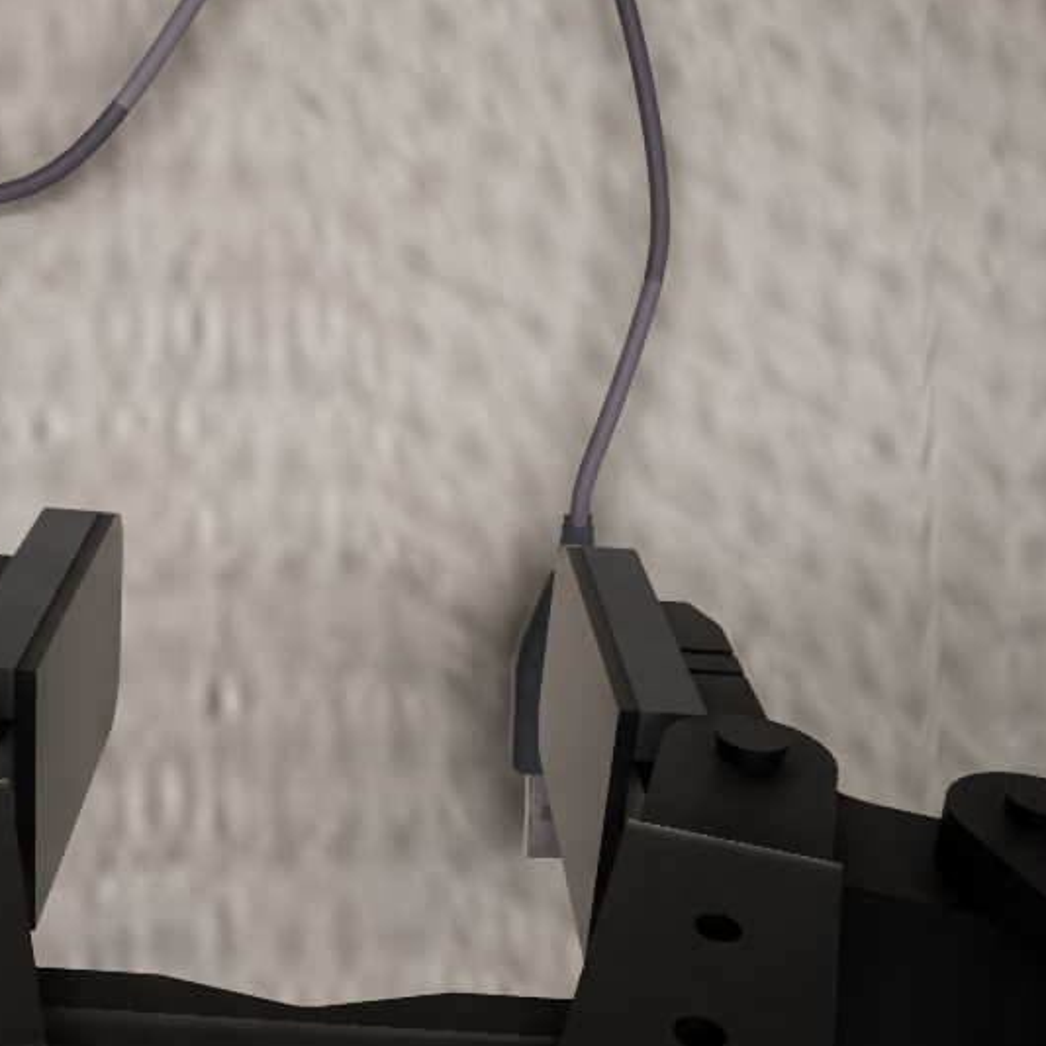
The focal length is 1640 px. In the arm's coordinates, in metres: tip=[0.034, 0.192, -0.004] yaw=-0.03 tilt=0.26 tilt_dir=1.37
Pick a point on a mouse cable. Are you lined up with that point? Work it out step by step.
Mouse cable: pixel (53, 171)
Where the gripper would land: (315, 541)
Offset right in the image ≈ -0.039 m
Offset up in the image ≈ 0.049 m
Image right, in the arm's axes = (cos(yaw), sin(yaw)) = (cos(-0.03), sin(-0.03)) = (1.000, -0.030)
Image up, in the arm's axes = (-sin(yaw), cos(yaw)) = (0.030, 1.000)
Move = offset right × image right + offset up × image up = -0.039 × (1.000, -0.030) + 0.049 × (0.030, 1.000) = (-0.038, 0.050) m
New position = tip + move = (0.034, 0.192) + (-0.038, 0.050) = (-0.004, 0.242) m
Distance to move = √((-0.038)² + 0.050²) = 0.063 m
Lined up (within 0.02 m)? 0.063 ≥ 0.02, so no
